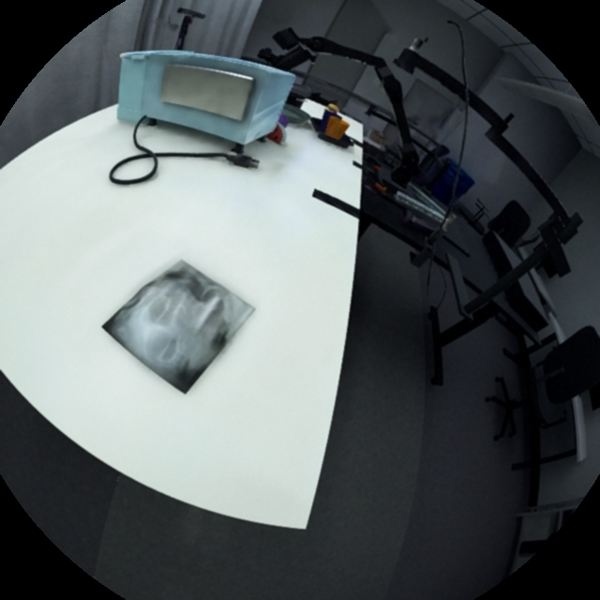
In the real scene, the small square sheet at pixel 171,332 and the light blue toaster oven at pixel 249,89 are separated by 0.439 m, point to point.
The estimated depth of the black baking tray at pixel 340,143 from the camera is 0.714 m.
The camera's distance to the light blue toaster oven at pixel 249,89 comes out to 0.317 m.
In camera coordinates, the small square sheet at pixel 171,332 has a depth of 0.208 m.
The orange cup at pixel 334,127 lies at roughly 0.677 m from the camera.
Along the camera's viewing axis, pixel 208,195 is 0.349 m out.
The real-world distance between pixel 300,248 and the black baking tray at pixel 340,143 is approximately 0.612 m.
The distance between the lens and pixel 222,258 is 0.295 m.
